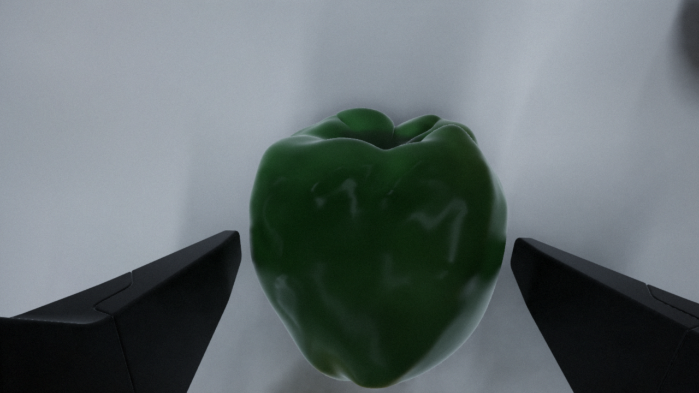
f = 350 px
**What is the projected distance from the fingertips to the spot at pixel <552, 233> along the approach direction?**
3.0 cm

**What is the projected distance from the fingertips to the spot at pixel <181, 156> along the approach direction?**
7.5 cm

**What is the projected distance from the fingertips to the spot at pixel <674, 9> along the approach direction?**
3.9 cm

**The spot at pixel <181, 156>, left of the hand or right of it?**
left

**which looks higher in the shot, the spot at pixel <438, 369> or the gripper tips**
the gripper tips

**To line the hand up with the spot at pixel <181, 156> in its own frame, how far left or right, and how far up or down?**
9.5 cm to the left, then 1.0 cm up

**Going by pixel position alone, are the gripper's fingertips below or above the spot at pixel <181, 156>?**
below

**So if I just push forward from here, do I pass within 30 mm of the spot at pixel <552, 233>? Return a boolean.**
false

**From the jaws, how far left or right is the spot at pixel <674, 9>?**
10.2 cm to the right

